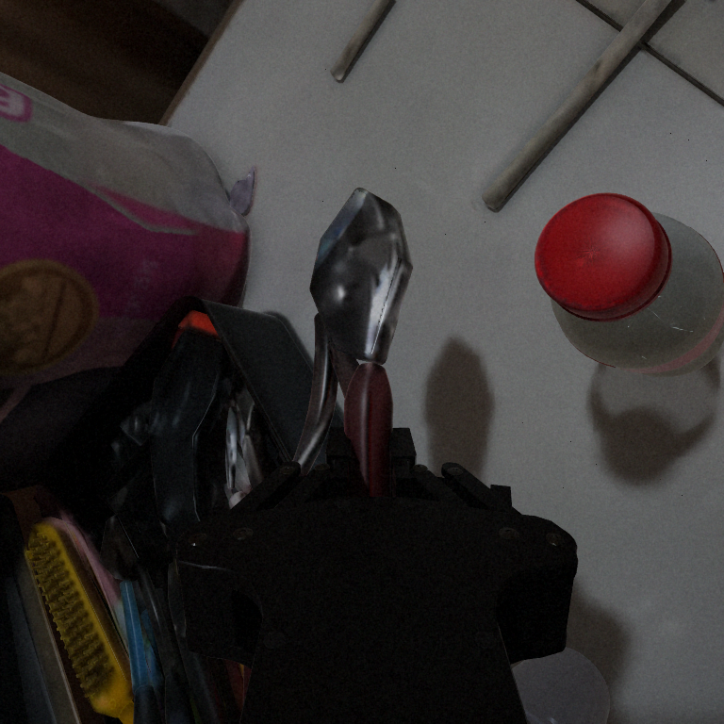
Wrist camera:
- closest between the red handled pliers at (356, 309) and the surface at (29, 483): the red handled pliers at (356, 309)
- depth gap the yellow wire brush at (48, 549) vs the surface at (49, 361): 3 inches
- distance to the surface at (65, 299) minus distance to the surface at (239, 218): -5 inches
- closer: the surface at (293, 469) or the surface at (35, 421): the surface at (293, 469)
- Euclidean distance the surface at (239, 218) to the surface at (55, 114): 6 inches
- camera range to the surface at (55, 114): 13 inches
